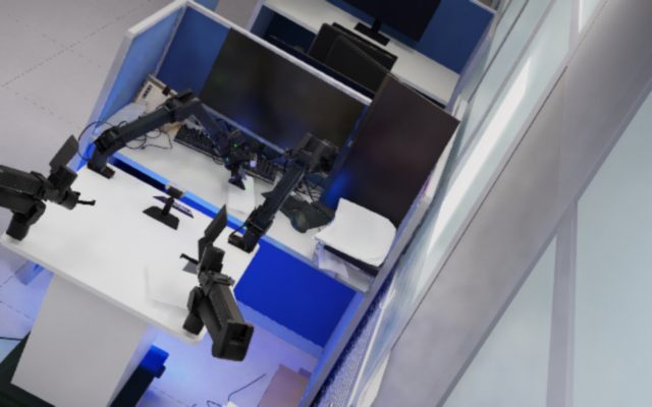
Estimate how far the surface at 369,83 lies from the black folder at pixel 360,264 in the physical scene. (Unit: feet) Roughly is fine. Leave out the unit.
6
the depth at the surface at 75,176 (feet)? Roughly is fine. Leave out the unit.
12
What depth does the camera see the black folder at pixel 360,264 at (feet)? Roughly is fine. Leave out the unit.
14
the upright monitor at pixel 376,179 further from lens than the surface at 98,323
yep
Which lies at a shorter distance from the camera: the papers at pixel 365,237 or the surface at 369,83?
papers at pixel 365,237
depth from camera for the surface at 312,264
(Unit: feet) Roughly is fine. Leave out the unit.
14
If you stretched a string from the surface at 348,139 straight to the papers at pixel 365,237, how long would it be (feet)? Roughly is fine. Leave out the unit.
2
